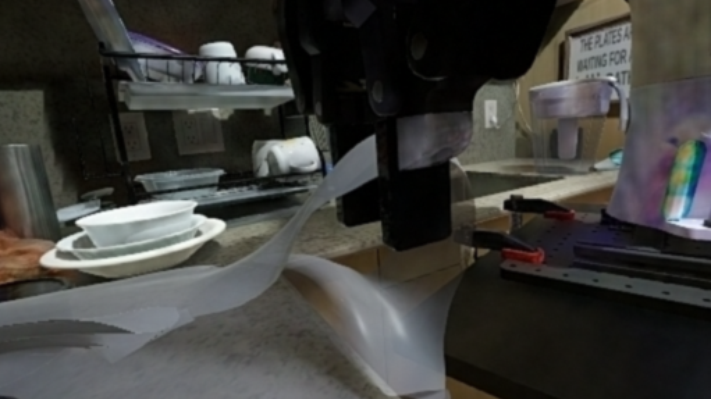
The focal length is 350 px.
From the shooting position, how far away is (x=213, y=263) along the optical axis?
1.603 ft

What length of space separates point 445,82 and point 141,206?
1.956 feet

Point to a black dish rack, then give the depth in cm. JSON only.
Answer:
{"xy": [150, 95], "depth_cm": 67.9}

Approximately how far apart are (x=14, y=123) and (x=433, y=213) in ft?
3.42

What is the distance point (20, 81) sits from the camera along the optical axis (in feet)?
2.53

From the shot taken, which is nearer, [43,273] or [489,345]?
[489,345]

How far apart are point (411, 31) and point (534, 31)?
26 mm

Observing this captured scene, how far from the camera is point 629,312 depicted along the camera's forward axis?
29.5 cm

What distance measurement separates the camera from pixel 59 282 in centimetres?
31.2

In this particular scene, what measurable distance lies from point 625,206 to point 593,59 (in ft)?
3.80

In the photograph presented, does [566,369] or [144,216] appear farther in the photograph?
[144,216]

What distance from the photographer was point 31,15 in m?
0.77

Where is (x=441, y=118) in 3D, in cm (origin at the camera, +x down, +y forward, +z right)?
(-2.0, 8.4, 2.1)

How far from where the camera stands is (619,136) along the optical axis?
3.987 feet

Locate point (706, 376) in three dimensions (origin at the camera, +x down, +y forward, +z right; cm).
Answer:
(11.2, 21.6, 22.2)

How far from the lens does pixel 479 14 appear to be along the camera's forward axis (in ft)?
0.21

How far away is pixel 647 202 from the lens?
34.5cm

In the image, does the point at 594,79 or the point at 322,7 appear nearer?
the point at 322,7

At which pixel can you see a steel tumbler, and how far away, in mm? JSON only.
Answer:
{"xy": [4, 167], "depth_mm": 526}
